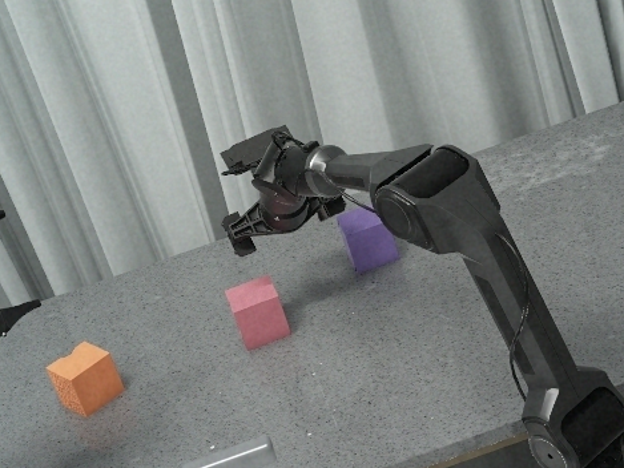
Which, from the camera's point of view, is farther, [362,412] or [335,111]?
[335,111]

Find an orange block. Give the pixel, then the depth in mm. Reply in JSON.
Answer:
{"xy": [77, 375], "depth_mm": 1769}

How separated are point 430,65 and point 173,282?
0.481 metres

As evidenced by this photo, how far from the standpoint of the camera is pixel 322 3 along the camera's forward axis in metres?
1.983

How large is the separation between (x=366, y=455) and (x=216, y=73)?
0.666m

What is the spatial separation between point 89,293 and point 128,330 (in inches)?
5.89

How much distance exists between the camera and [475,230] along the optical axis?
4.485 ft

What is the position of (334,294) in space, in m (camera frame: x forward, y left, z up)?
(1.878, -0.030, -0.079)

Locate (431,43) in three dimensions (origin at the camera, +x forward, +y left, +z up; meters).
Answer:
(2.046, -0.171, 0.273)

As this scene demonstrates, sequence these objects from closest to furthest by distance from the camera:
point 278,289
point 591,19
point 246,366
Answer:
point 246,366
point 278,289
point 591,19

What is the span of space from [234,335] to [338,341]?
15.5 centimetres

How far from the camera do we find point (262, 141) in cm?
176.5

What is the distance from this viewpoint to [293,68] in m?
2.048

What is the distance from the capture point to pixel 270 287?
1815 mm

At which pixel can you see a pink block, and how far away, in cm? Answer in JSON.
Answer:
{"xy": [257, 323], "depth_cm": 180.4}

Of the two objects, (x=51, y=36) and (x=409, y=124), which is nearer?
(x=51, y=36)

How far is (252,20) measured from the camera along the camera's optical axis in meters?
1.992

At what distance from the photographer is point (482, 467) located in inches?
93.62

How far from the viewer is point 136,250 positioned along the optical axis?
83.12 inches
